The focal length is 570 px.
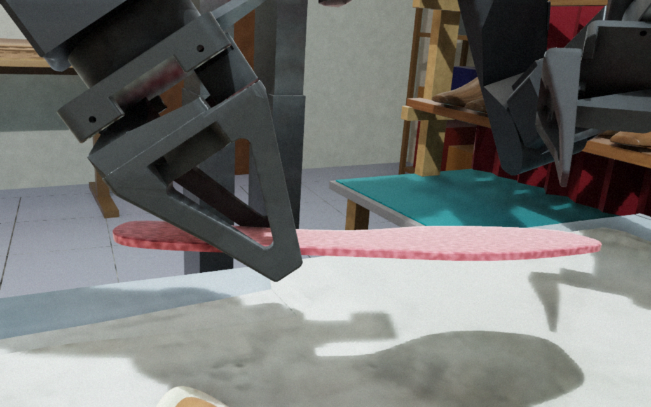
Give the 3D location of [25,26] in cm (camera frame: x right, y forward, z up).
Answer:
(-10.6, 20.1, 6.3)

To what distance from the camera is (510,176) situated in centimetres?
137.6

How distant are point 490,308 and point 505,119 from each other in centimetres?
31.3

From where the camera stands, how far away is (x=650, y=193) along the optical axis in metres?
1.05

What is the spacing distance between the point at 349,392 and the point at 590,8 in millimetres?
1086

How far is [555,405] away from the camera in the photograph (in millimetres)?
325

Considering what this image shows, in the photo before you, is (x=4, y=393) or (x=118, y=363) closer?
(x=4, y=393)

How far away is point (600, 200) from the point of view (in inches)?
46.27

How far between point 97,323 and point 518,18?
552mm

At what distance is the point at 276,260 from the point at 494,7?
1.698 feet

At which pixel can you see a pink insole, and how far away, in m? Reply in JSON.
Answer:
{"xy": [409, 239], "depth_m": 0.276}

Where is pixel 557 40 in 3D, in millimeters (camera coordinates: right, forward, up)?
(497, 1219, 350)

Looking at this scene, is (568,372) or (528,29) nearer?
(568,372)

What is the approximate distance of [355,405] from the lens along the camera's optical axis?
0.31 m

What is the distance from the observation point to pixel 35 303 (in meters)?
0.40

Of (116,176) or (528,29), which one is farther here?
(528,29)

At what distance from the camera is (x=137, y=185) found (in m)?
0.21

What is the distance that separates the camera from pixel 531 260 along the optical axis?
534 millimetres
